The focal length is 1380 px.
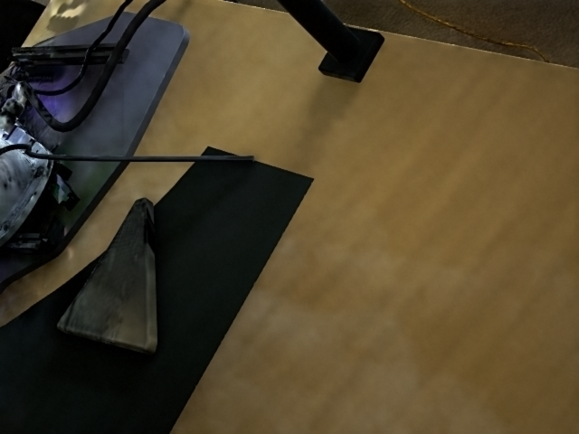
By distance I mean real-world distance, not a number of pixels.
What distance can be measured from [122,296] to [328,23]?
1.253ft

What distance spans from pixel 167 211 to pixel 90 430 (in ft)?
0.889

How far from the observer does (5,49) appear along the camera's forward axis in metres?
2.506

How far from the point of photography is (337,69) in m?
1.527

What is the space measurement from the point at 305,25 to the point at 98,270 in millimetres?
377

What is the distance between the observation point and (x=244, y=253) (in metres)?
1.493

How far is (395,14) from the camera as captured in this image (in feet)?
8.761

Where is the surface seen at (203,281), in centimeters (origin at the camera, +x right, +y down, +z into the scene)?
(-9.5, 7.1, 151.0)

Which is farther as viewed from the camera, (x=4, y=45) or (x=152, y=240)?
(x=4, y=45)

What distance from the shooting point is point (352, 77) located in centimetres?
150.9

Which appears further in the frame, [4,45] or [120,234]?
[4,45]

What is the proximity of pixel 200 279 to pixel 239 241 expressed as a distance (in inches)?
2.38

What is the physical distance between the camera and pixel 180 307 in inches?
59.49

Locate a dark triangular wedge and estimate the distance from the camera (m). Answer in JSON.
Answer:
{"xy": [124, 322], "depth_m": 1.527}

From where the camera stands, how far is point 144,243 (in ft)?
5.155

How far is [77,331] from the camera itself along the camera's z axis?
5.138 feet

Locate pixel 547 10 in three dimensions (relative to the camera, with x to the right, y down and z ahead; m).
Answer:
(0.458, -0.366, 2.445)
